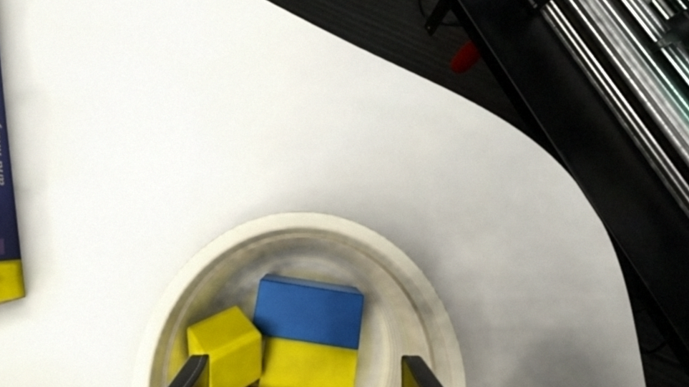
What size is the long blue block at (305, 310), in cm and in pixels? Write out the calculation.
Real span ≈ 5.8 cm
Endpoints: (256, 303), (361, 319)
Span in pixels = sqrt((361 - 256)^2 + (319 - 303)^2) = 106 px
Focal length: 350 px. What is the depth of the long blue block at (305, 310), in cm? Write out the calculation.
Depth = focal length * real span / span in pixels = 350 * 5.8 / 106 = 19.2 cm
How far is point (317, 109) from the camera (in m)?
0.26
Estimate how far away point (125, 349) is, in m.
0.22
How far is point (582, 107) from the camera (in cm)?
26.5
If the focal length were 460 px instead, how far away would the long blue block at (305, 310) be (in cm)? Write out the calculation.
Depth = focal length * real span / span in pixels = 460 * 5.8 / 106 = 25.2 cm
